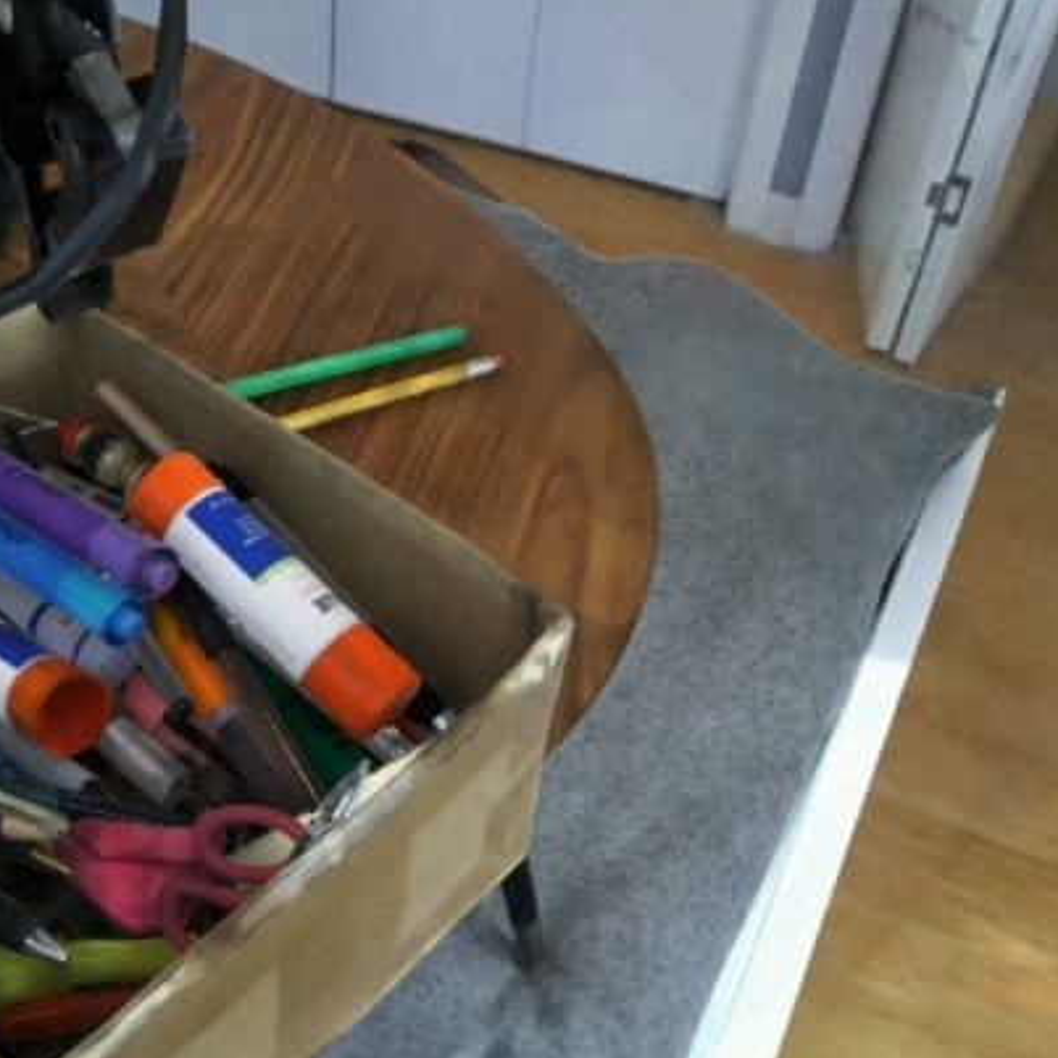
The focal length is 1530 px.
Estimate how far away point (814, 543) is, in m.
1.352
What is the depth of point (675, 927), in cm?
107.0
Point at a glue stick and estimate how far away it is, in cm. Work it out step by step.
Location: (222, 530)
Endpoints: (147, 472), (325, 647)
Apparent size = sqrt((325 - 147)^2 + (647 - 472)^2) = 250 px
Real size ≈ 7.7 cm
Distance from the camera = focal length * real size / apparent size = 1530 * 7.7 / 250 = 47.1 cm
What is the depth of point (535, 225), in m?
1.610
